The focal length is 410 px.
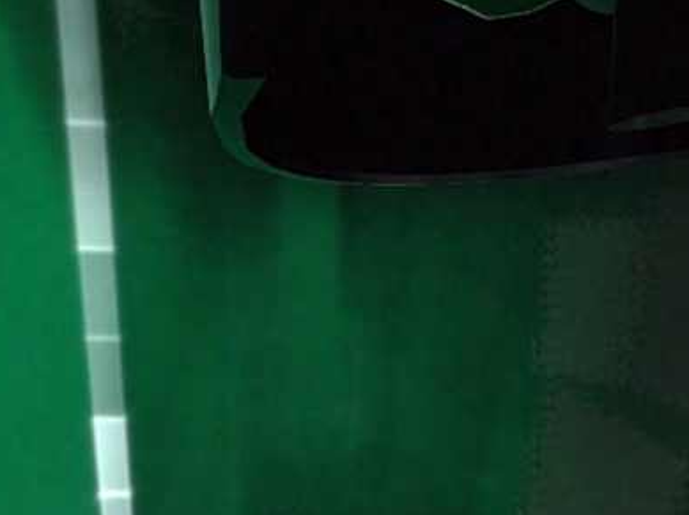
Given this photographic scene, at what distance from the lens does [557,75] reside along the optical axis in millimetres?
54

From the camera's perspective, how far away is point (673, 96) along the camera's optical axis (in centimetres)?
2.6

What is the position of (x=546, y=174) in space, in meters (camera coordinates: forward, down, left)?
(0.055, -0.008, -0.022)

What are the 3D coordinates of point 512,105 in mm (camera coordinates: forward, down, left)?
(55, -16, -18)

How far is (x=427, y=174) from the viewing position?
53 mm

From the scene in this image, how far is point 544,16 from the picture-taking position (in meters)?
0.054

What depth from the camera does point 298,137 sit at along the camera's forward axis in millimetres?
38

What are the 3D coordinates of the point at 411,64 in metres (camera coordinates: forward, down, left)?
(0.051, -0.020, -0.006)

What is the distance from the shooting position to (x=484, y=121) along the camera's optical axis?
0.179 feet

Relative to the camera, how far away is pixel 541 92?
0.055 metres

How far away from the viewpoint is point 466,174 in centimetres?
5.5

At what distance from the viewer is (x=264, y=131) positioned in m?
0.031
